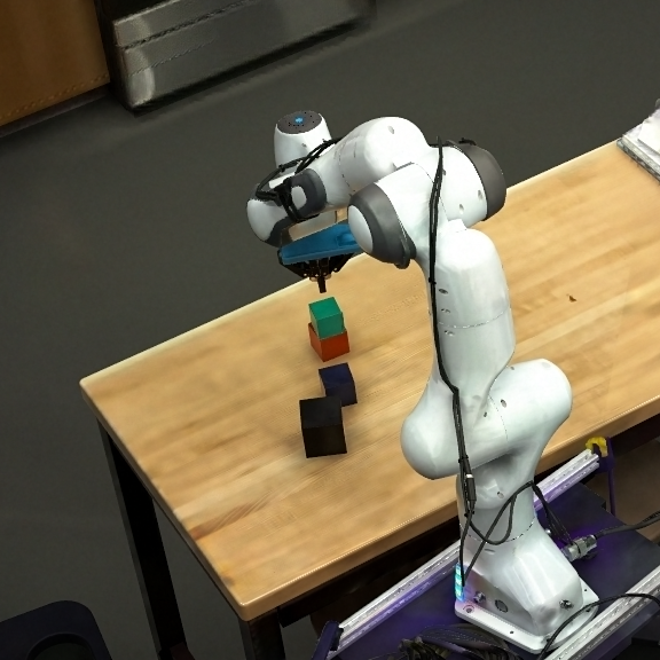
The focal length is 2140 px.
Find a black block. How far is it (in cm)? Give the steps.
Position in the image: (329, 422)
Edges: (319, 397), (326, 455)
Size in pixels = √((326 - 319)² + (455 - 397)²) = 58 px
Real size ≈ 9.3 cm
Distance from the camera = focal length · real size / size in pixels = 2140 · 9.3 / 58 = 343.1 cm
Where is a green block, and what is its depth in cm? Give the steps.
Position in the image: (327, 319)
Edges: (321, 300), (332, 335)
Size in pixels = √((332 - 321)² + (335 - 300)²) = 37 px
Real size ≈ 6.1 cm
Distance from the camera = focal length · real size / size in pixels = 2140 · 6.1 / 37 = 352.8 cm
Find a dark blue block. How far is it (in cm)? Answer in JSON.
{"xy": [329, 382], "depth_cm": 346.6}
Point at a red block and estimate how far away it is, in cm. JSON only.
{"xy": [324, 348], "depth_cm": 355.5}
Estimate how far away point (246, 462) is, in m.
3.417
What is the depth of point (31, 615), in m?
3.832
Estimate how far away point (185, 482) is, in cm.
339.3
